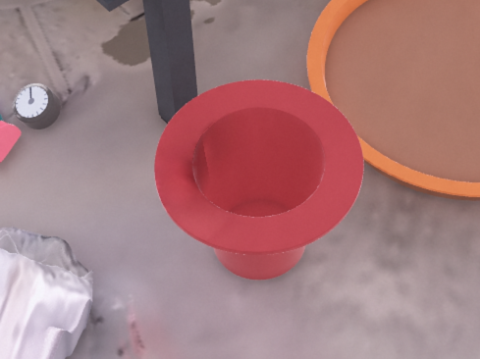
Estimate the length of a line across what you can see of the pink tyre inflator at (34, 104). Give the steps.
Physical size ≈ 6.7 cm
Edge pixels: (20, 90), (53, 123)
Apparent size = √((53 − 20)² + (123 − 90)²) = 47 px
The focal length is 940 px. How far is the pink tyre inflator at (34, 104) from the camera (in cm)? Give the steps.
Distance = focal length × physical size ÷ apparent size = 940 × 6.7 ÷ 47 = 134.0 cm
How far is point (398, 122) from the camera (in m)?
1.354
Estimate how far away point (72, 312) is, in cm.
109.0
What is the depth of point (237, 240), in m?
1.043
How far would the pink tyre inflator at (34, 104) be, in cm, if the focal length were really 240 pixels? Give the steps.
Distance = focal length × physical size ÷ apparent size = 240 × 6.7 ÷ 47 = 34.2 cm
